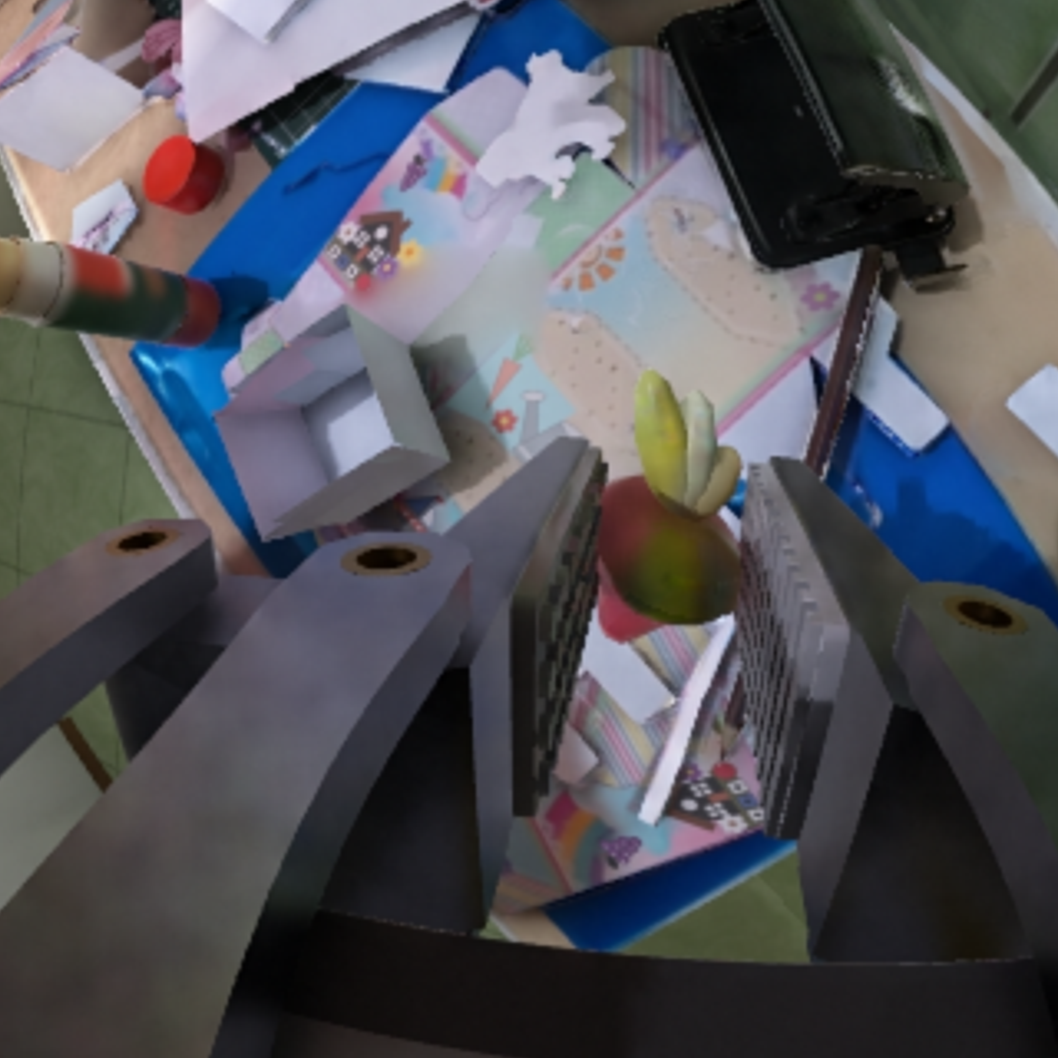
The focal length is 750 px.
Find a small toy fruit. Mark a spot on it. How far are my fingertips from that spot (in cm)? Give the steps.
Where the fingertips would meet: pixel (672, 531), depth: about 10.5 cm
Small toy fruit: pixel (672, 504), depth: about 10.0 cm
Forward = object depth - fingertip depth = 10.0 - 10.5 = -0.5 cm
Right of the fingertips: about 0.0 cm
Down from the fingertips: about -0.3 cm
Total distance = sqrt(forward^2 + right^2 + down^2) = sqrt((-0.5)^2 + 0.0^2 + (-0.3)^2) = 0.6 cm
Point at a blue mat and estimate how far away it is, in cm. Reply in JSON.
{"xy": [252, 246], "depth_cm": 25.3}
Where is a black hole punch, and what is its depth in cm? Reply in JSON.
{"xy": [801, 160], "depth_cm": 21.0}
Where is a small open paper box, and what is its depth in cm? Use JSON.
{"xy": [332, 461], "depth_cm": 25.5}
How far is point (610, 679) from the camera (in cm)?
25.3
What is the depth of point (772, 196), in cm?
21.4
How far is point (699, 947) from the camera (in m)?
1.469
